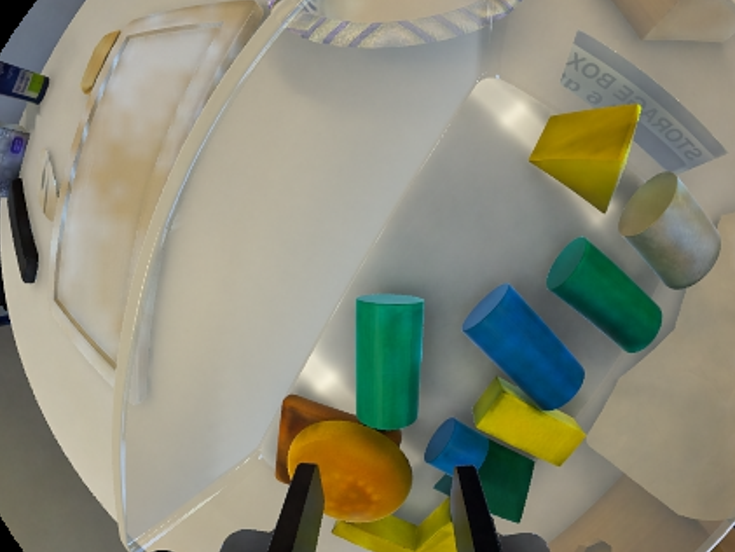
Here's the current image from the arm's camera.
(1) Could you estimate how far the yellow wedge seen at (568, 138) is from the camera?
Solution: Around 113 mm.
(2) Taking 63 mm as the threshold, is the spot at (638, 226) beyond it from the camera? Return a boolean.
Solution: True
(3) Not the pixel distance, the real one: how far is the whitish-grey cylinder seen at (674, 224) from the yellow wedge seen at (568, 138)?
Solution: Around 63 mm.
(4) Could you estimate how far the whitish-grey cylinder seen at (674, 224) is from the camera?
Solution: Around 87 mm.
